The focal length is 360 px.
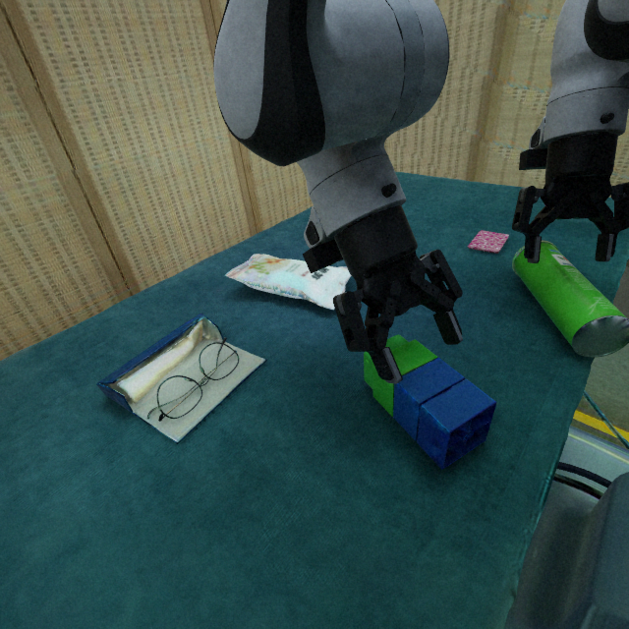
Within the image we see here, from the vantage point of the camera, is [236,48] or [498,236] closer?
[236,48]

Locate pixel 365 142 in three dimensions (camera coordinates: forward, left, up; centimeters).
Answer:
(32.5, -4.5, 15.4)

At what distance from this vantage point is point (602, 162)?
454mm

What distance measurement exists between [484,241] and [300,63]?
0.649 m

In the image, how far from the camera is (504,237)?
75.5cm

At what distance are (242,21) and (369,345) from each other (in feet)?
0.850

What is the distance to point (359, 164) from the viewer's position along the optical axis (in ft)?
1.086

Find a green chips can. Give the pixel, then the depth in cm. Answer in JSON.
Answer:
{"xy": [586, 316], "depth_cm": 45.1}

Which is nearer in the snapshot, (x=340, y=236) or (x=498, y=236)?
(x=340, y=236)

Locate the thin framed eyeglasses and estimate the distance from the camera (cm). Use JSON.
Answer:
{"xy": [218, 364], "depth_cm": 49.9}

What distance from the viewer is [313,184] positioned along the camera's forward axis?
1.161 feet

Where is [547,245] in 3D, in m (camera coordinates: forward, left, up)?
(0.587, -0.376, 0.112)

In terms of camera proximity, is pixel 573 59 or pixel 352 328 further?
pixel 573 59

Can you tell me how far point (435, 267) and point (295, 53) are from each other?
25.8 centimetres

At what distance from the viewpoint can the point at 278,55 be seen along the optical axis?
204 mm

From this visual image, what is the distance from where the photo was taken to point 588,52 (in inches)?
16.96

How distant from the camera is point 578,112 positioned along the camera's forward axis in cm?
44.6

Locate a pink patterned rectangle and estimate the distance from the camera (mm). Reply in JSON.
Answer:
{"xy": [493, 241], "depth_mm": 745}

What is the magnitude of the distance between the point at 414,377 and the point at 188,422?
0.274 metres

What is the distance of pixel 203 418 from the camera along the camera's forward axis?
0.449 m
